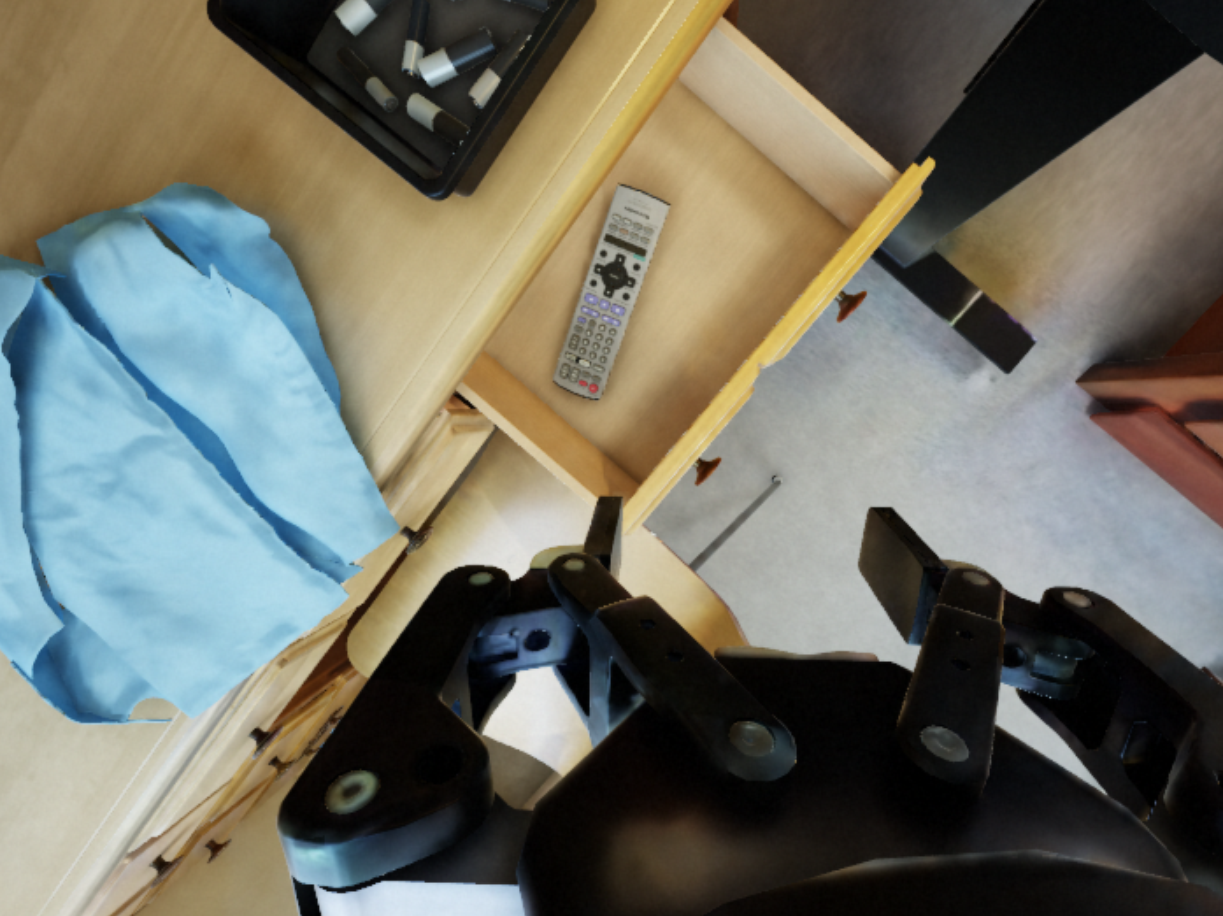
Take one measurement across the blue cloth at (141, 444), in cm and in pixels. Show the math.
Physical size ~ 34.2 cm
Opposite edges: (56, 230), (237, 684)
Size in the image = sqrt((237 - 56)**2 + (684 - 230)**2) = 489 px
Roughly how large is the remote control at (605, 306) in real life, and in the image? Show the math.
Physical size ~ 19.4 cm
Opposite edges: (576, 394), (645, 191)
Size in the image = sqrt((645 - 576)**2 + (394 - 191)**2) = 214 px
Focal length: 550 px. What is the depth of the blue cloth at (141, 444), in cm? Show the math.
Depth = focal length * physical size / size in the image = 550 * 34.2 / 489 = 38.5 cm
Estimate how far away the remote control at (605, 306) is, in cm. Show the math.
Depth = focal length * physical size / size in the image = 550 * 19.4 / 214 = 49.9 cm
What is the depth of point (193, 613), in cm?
39.1
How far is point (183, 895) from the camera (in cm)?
82.6
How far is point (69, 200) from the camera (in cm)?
38.8
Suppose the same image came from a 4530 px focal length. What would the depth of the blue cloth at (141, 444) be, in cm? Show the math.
Depth = focal length * physical size / size in the image = 4530 * 34.2 / 489 = 316.8 cm
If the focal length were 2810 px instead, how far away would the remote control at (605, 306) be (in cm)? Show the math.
Depth = focal length * physical size / size in the image = 2810 * 19.4 / 214 = 254.7 cm
